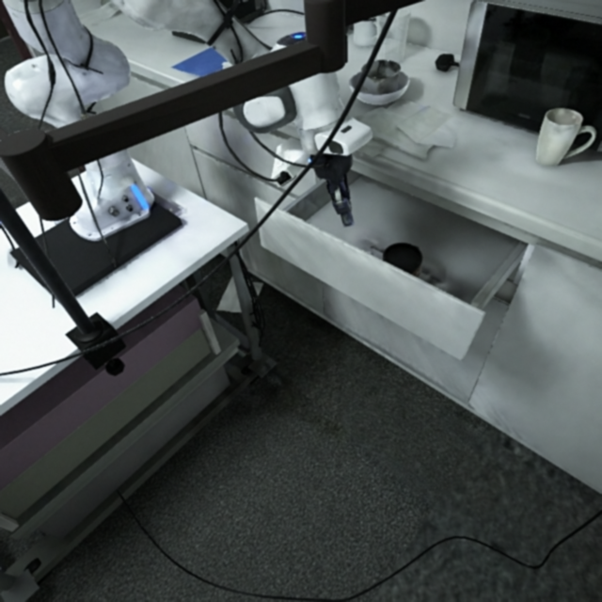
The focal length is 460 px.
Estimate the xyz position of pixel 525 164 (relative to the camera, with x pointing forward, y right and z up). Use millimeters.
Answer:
(1017, 498, 304)

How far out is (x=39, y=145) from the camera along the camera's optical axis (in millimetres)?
298

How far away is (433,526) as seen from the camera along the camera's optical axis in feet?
4.514

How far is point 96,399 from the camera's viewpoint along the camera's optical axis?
1.180 m

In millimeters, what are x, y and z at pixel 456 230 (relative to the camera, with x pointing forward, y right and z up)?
(1182, 401, 181)

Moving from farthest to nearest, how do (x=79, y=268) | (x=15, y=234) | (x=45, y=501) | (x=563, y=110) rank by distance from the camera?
(x=45, y=501), (x=79, y=268), (x=563, y=110), (x=15, y=234)

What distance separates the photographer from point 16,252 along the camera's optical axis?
114.6 cm

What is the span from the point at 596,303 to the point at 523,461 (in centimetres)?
75.4

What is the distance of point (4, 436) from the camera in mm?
1053

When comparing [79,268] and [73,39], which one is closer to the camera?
[73,39]

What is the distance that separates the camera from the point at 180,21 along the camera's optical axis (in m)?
0.719

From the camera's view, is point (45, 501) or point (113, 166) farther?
point (45, 501)

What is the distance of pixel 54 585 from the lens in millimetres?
1354

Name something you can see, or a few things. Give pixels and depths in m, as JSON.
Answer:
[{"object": "paper towel", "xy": [430, 132], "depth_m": 1.118}, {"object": "tall white mug", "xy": [561, 119], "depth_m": 0.976}]

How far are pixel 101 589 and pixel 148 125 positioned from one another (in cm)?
147.3

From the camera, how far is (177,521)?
1442mm

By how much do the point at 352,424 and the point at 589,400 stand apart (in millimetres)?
740

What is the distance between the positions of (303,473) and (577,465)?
2.655 feet
